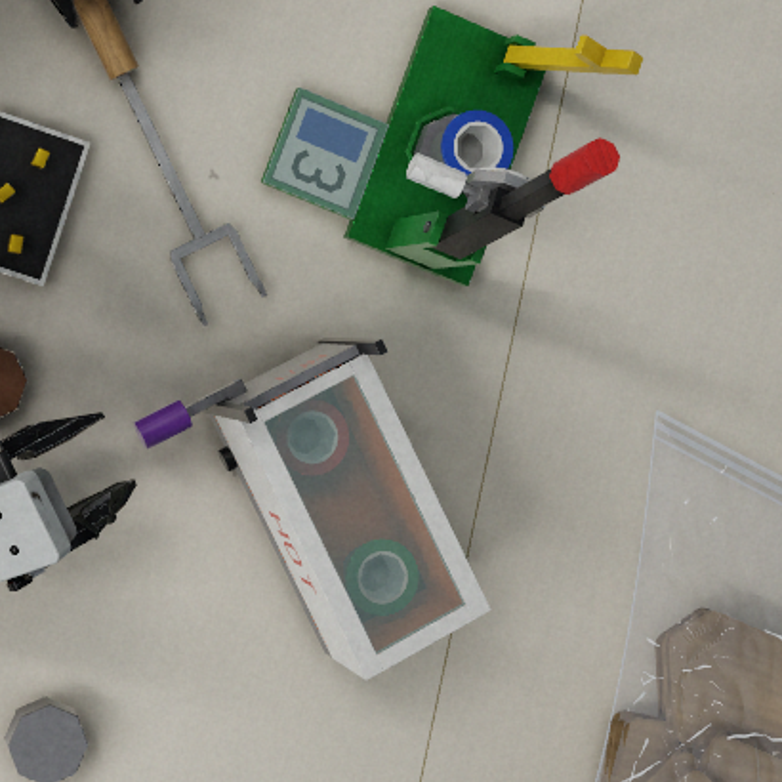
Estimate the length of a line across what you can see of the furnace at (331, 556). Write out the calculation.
True size ≈ 18.2 cm
Endpoints: (256, 377), (380, 672)
Size in pixels = sqrt((380 - 256)^2 + (672 - 377)^2) = 320 px
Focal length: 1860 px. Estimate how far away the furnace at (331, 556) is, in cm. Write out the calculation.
Distance from the camera = focal length * true size / size in pixels = 1860 * 18.2 / 320 = 105.8 cm
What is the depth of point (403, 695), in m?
1.154
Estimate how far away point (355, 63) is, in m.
1.175
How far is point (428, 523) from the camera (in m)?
1.068
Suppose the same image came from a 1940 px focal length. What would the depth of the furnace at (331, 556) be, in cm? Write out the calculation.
Distance from the camera = focal length * true size / size in pixels = 1940 * 18.2 / 320 = 110.3 cm
